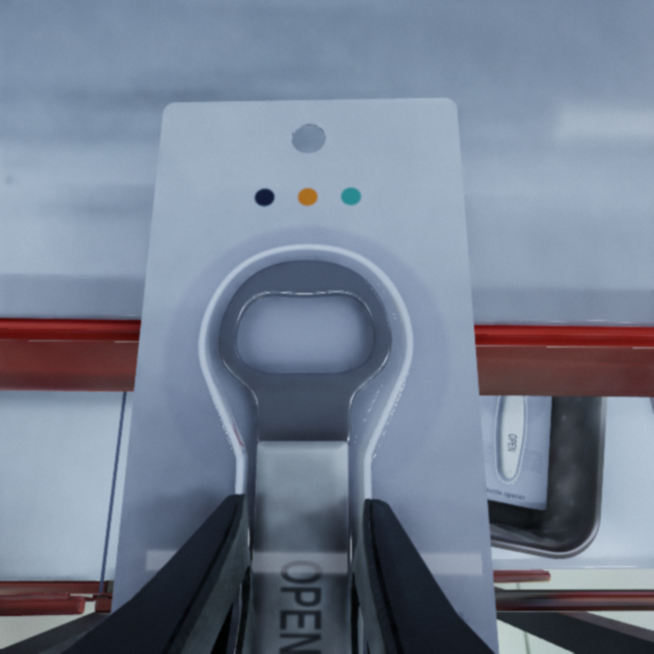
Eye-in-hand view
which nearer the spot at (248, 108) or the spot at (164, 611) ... The spot at (164, 611)
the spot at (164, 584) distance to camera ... 6.9 cm
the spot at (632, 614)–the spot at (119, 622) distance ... 137.6 cm
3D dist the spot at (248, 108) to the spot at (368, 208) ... 4.0 cm
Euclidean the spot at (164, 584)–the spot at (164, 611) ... 0.6 cm
